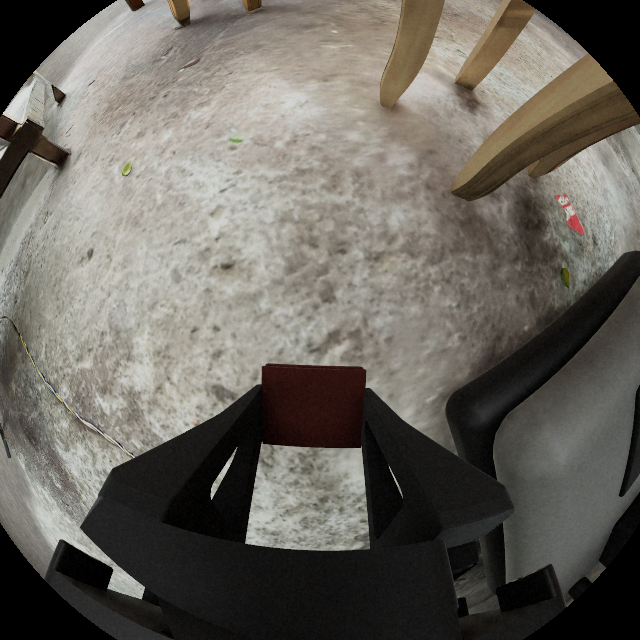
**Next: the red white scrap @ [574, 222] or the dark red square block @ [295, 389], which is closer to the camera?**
The dark red square block.

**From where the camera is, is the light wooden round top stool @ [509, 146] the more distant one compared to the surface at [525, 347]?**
No.

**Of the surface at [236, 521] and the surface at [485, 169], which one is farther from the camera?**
The surface at [485, 169].

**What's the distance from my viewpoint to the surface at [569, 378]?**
14.0 cm.

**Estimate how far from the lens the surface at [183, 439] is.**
5.7 cm.

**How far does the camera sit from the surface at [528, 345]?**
22.1 cm.

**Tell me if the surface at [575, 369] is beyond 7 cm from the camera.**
Yes.

